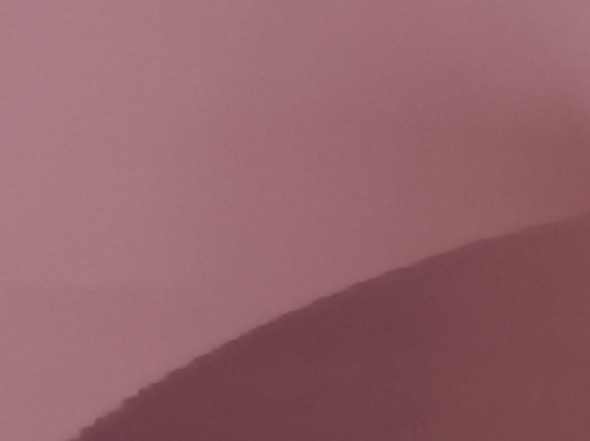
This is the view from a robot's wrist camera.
The spot at pixel (x=355, y=127) appears at a camera distance of 7 centimeters.
From the spot at pixel (x=542, y=353) to the spot at pixel (x=187, y=75) it is 2 centimeters.
The spot at pixel (x=371, y=380) lies at roughly 7 centimeters from the camera.
From the viewpoint of this photo, the spot at pixel (x=283, y=255) is 7 centimeters away.
The spot at pixel (x=547, y=378) lies at roughly 7 centimeters from the camera.
